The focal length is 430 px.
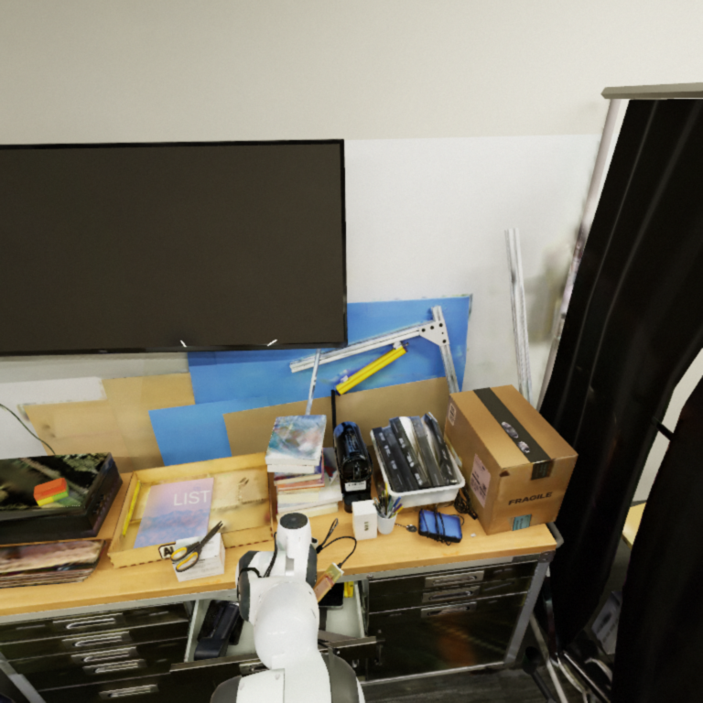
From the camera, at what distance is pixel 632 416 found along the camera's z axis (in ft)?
4.38

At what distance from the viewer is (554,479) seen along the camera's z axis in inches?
53.05

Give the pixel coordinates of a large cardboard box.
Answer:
[506,445]

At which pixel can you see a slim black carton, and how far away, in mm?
(390, 463), 1490 mm

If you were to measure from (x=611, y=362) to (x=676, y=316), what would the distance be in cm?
36.1

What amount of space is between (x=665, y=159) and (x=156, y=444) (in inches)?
87.36

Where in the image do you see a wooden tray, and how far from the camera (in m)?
[248, 482], 1.633 m

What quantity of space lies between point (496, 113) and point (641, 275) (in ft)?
2.41

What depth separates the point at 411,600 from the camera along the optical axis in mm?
1456

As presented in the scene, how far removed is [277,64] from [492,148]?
0.79m

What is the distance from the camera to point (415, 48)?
137.4 centimetres

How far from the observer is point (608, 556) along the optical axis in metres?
1.59

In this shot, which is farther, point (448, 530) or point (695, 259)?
point (448, 530)

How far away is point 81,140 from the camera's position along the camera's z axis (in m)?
1.39

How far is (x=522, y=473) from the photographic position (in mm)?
1298

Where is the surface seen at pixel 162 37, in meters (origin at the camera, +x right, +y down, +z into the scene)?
(-0.568, -0.946, 1.285)

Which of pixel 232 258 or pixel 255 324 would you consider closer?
pixel 232 258

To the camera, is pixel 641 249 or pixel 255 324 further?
pixel 255 324

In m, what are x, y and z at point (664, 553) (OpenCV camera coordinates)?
(0.920, 0.594, 1.258)

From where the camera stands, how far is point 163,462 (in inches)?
81.21
